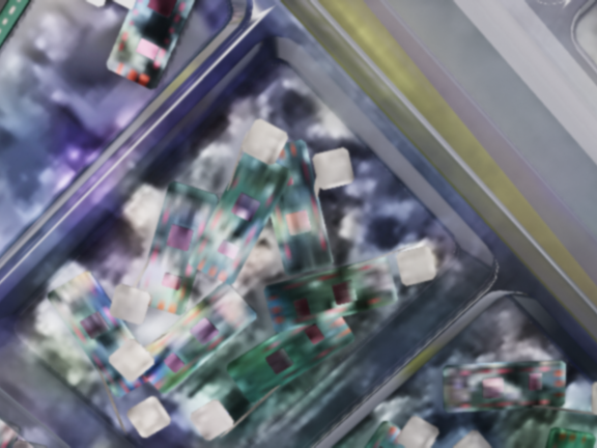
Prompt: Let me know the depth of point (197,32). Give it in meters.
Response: 0.141

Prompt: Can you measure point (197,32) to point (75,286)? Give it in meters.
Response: 0.061

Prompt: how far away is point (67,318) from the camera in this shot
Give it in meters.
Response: 0.152

